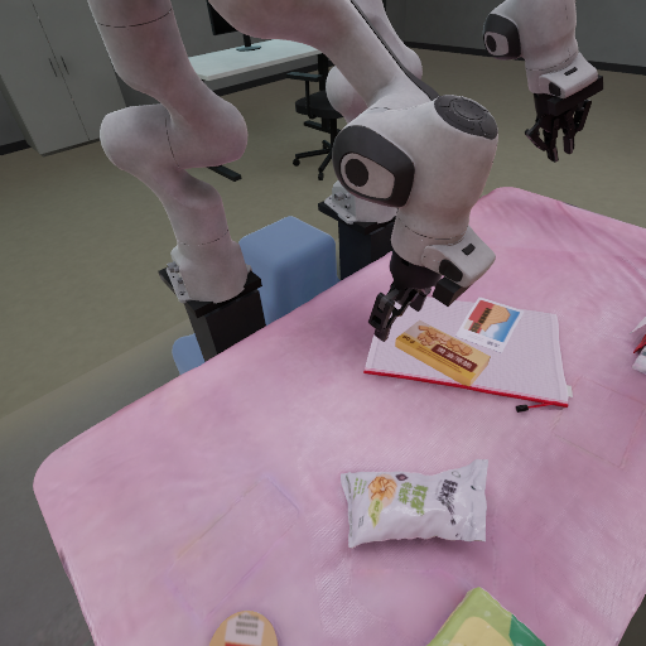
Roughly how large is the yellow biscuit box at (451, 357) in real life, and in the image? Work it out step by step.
Real size ≈ 15.8 cm
Edges: (404, 331), (481, 373)
Size in pixels = √((481 − 404)² + (373 − 331)²) = 88 px
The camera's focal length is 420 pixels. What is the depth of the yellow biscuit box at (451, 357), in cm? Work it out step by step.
Depth = focal length × real size ÷ size in pixels = 420 × 15.8 ÷ 88 = 75.4 cm
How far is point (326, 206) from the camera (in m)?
1.239
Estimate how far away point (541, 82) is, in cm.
80.2
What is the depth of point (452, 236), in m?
0.501
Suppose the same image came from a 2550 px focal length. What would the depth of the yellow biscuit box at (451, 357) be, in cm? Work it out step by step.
Depth = focal length × real size ÷ size in pixels = 2550 × 15.8 ÷ 88 = 457.8 cm
